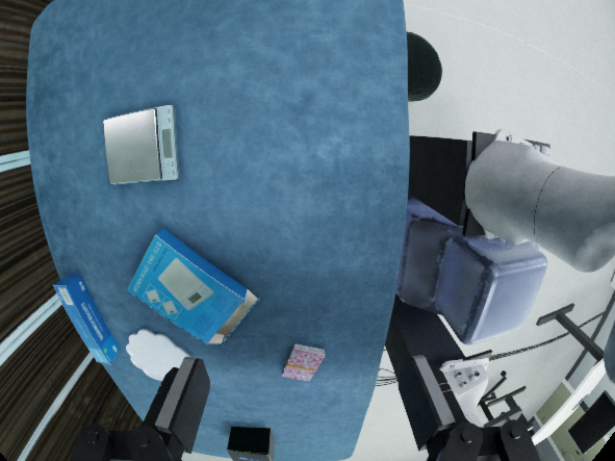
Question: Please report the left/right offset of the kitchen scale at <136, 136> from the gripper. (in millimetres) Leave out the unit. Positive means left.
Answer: +234

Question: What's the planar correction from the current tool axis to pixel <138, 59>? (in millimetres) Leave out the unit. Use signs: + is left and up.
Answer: (+243, +227)

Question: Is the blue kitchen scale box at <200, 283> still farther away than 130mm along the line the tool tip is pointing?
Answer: Yes.

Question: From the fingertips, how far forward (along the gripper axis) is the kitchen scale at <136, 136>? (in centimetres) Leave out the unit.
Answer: 25.6

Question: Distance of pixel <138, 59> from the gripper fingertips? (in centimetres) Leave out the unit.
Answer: 43.1

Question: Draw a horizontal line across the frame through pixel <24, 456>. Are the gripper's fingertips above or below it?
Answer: Above.

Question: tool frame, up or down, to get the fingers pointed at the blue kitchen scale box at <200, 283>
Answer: down

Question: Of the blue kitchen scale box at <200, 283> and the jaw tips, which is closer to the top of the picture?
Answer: The blue kitchen scale box at <200, 283>.

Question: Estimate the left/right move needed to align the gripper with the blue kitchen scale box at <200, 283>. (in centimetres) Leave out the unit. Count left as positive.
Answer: +15.3

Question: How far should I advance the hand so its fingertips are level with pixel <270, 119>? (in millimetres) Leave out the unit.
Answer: 276

